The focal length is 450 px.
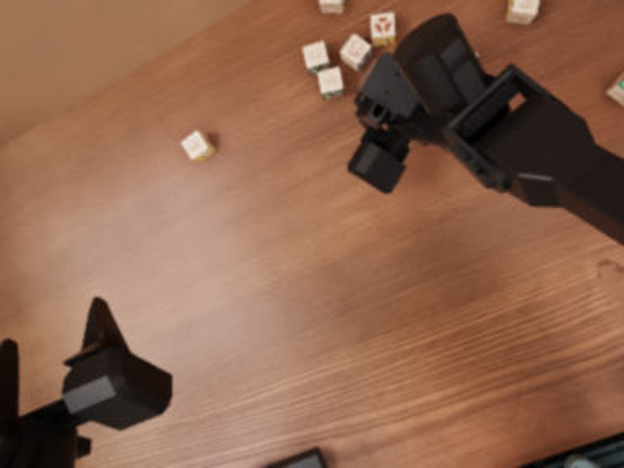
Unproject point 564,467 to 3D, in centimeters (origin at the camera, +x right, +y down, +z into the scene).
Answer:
(31.7, 29.3, 57.7)

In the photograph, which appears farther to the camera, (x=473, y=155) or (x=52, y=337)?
(x=52, y=337)

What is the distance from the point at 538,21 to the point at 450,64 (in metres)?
0.330

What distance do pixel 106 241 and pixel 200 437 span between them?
1.064ft

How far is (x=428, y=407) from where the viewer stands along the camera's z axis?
62.1cm

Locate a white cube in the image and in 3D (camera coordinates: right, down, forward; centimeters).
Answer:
(330, 88), at (2.4, -19.1, 59.7)

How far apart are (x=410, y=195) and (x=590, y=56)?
0.282m

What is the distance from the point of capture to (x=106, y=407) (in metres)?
0.275

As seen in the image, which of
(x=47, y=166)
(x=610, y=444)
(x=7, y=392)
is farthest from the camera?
(x=47, y=166)

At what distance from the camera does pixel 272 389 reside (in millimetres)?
650

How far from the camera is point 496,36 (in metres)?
0.596

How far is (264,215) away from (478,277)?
303 millimetres

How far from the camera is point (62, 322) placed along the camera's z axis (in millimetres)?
693

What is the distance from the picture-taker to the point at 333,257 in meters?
0.633

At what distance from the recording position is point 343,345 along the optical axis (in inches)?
24.97

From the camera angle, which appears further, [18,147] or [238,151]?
[18,147]

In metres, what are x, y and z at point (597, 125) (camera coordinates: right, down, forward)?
(0.361, -0.137, 0.582)

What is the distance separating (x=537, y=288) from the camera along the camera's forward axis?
0.597m
